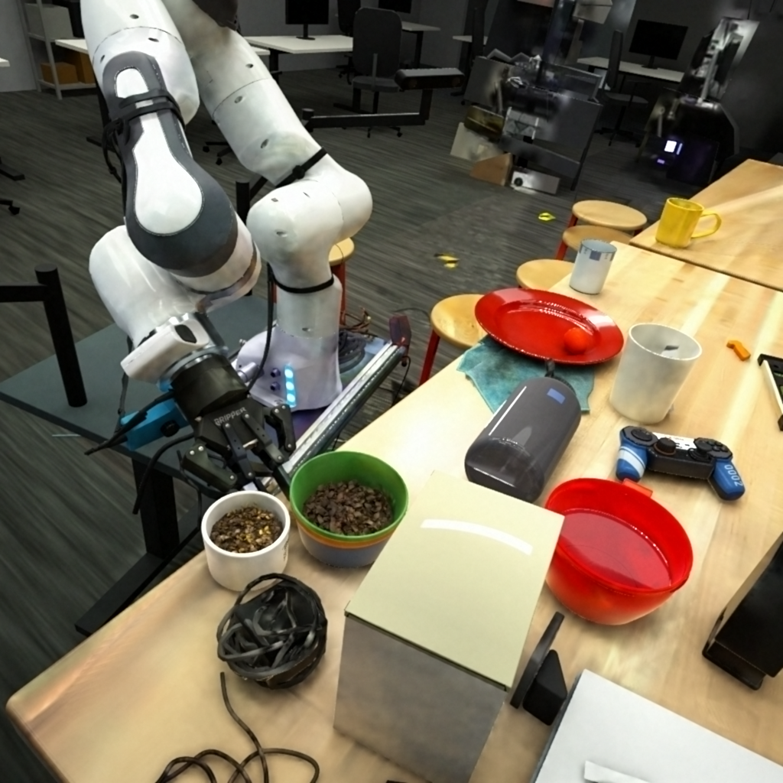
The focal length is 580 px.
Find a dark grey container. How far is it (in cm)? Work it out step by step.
Position in the image: (531, 411)
Edges: (491, 418), (561, 457)
Span in the image = √((561 - 491)² + (457 - 418)²) = 80 px
True span ≈ 9.1 cm
Distance = focal length · true span / span in the image = 580 · 9.1 / 80 = 66.0 cm
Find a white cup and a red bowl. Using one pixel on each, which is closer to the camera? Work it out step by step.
White cup: at (644, 387), depth ≈ 80.7 cm
Red bowl: at (606, 530), depth ≈ 61.0 cm
Depths: 61.0 < 80.7
Closer to the camera: red bowl
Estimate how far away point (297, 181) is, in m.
0.915
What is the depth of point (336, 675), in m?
0.495
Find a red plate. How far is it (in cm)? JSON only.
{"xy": [544, 311], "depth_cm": 108.9}
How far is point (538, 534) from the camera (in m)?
0.443
